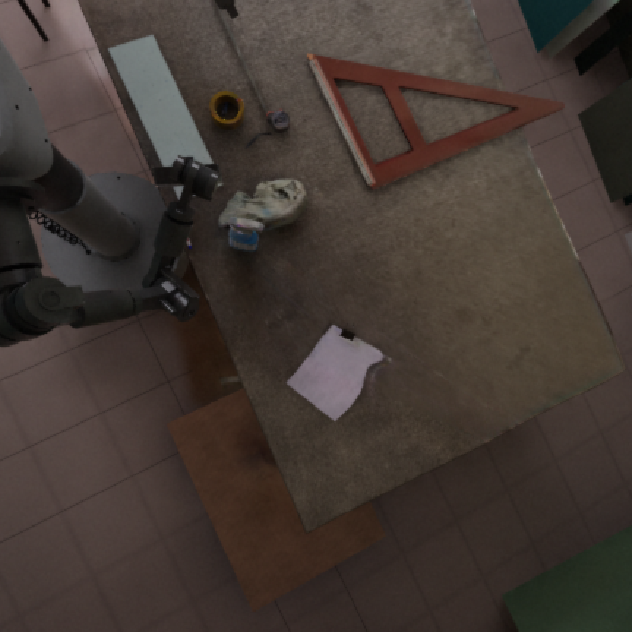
From this photo, how wide is the white paper sheet at (334, 392) in cm? Just the number. Answer: 25
Depth to the white board at (176, 120), please. Answer in cm. Just the number. Answer: 156
